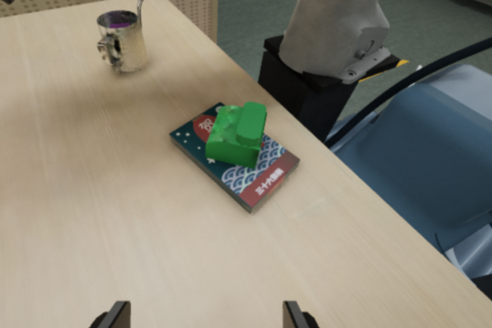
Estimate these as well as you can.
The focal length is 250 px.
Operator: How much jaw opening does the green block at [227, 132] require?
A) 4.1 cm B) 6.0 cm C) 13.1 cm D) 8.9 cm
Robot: B
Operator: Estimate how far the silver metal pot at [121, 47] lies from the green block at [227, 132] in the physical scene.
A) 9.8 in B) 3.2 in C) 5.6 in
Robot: A
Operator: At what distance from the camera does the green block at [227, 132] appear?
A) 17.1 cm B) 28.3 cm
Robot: B
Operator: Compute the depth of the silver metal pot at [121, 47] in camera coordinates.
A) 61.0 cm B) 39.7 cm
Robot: B
